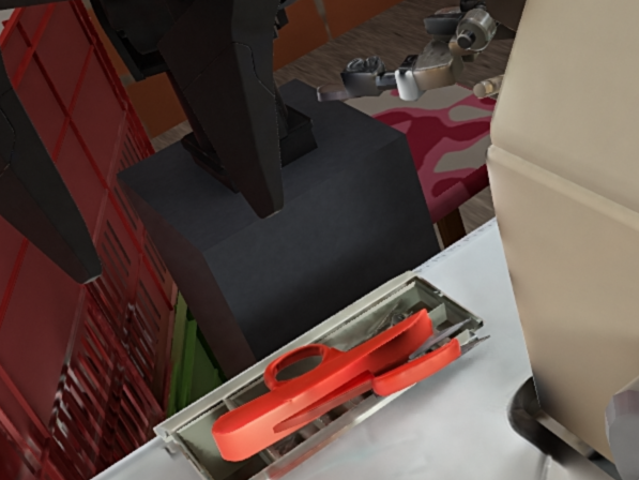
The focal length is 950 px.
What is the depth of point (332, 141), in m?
0.582
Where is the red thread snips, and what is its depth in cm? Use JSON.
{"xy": [316, 400], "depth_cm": 38.2}
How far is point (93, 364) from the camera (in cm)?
66.9
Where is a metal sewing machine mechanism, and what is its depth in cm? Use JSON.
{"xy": [469, 20], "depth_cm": 34.0}
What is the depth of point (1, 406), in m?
0.523
